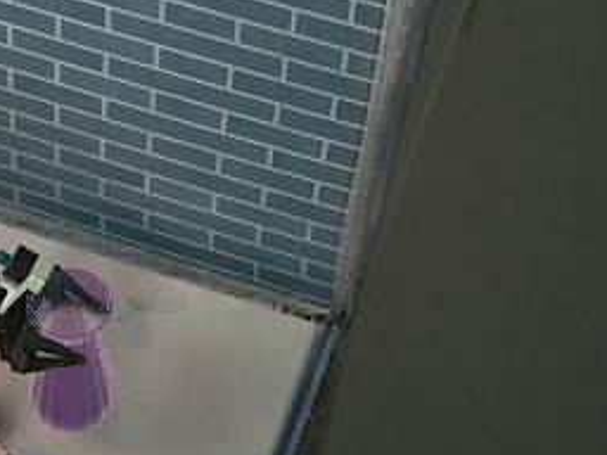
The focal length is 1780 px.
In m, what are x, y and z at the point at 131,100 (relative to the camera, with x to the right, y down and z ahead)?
(-0.212, -0.157, 2.199)

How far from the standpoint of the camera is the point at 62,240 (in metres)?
2.40

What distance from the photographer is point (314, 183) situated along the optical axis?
2223 mm

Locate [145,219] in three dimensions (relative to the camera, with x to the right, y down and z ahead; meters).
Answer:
(-0.211, -0.011, 2.385)

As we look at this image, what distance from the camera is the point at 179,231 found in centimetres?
238.3

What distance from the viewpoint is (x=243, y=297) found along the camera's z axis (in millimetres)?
2376

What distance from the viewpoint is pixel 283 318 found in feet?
7.69

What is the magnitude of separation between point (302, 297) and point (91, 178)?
0.33 metres

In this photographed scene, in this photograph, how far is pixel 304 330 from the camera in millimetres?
2337

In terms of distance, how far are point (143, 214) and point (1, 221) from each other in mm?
200

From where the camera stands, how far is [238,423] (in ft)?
7.36

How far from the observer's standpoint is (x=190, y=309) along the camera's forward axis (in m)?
2.34

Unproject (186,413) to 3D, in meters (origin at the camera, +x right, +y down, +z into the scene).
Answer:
(-0.147, 0.234, 2.242)

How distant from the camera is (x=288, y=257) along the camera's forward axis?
2358 mm

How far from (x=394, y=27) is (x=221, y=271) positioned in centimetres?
57.9
